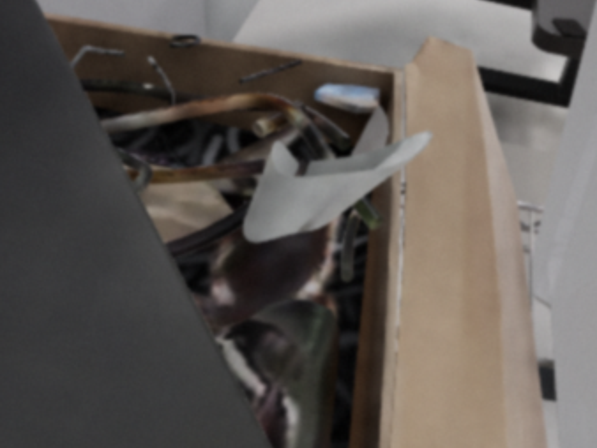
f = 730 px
(1) How long would a straight line from the curled whitish strip located at column 290, row 205 to pixel column 120, row 231 be (m)? Format: JSON
Solution: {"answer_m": 0.041}
(2) Between the curled whitish strip located at column 290, row 205 and pixel column 110, row 371, which is nearer the lens? Format: JSON
Solution: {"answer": "pixel column 110, row 371"}
(3) What is the true 3D distance from pixel column 143, row 314 to pixel column 472, row 196 (m)? Format: JSON
Solution: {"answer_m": 0.152}
